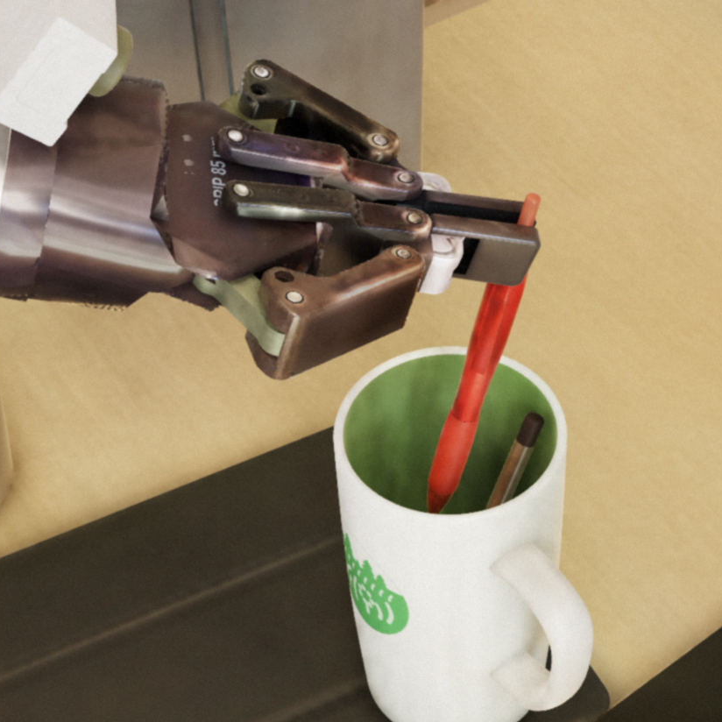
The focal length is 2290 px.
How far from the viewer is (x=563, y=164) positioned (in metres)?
1.176

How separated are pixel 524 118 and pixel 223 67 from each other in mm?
211

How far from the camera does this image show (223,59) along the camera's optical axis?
1048mm

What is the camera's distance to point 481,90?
1218mm

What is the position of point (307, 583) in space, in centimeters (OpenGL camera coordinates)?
(-2.3, -9.5, -98.2)

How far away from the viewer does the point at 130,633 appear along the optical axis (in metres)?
0.967

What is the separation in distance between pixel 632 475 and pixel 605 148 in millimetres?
221

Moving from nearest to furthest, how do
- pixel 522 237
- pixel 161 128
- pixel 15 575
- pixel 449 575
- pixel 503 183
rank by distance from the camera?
pixel 161 128, pixel 522 237, pixel 449 575, pixel 15 575, pixel 503 183

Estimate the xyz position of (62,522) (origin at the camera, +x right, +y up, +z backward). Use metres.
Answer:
(-0.133, -0.072, -1.027)

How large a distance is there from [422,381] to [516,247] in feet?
0.466

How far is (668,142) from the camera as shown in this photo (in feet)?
3.884

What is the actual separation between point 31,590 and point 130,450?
0.096m

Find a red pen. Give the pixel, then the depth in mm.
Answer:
[477,378], 791 mm

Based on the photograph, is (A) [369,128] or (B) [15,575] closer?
(A) [369,128]

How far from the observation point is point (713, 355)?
107.9 cm

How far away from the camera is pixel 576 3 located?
1266 millimetres

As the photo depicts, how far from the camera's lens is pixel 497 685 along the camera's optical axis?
891 mm

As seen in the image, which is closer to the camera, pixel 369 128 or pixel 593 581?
pixel 369 128
